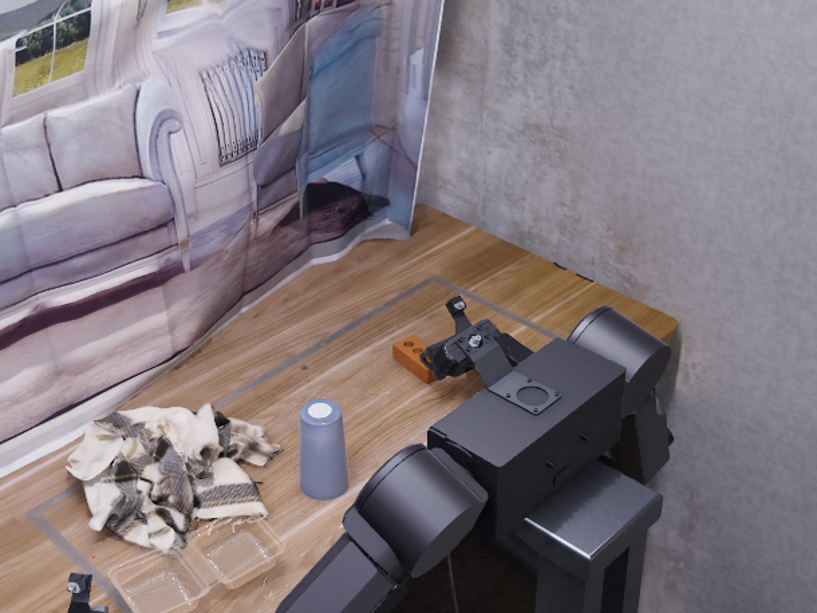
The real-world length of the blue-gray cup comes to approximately 0.6 feet.
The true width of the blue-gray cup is 0.3 feet.
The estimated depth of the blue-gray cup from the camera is 6.9 feet.
